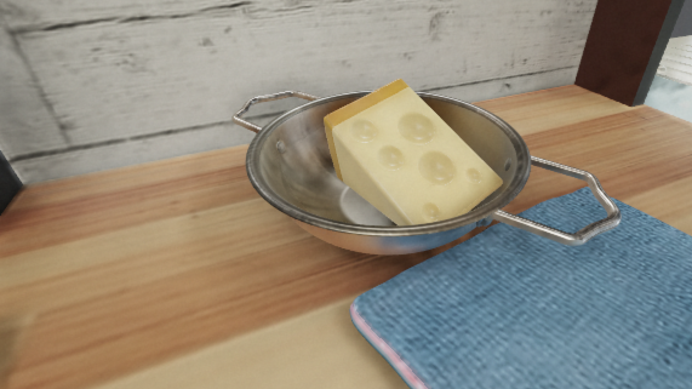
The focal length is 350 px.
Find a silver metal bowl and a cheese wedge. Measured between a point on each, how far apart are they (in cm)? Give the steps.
Silver metal bowl: pixel (285, 165), depth ≈ 13.6 cm
Cheese wedge: pixel (369, 153), depth ≈ 11.9 cm
Gap across the image ≈ 3.4 cm
Depth gap = 13.6 - 11.9 = 1.7 cm
Total distance = √(gap across the image² + depth gap²) = √(3.4² + 1.7²) = 3.8 cm
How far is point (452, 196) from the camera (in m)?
0.11
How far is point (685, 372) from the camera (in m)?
0.08
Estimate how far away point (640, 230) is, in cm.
11.6
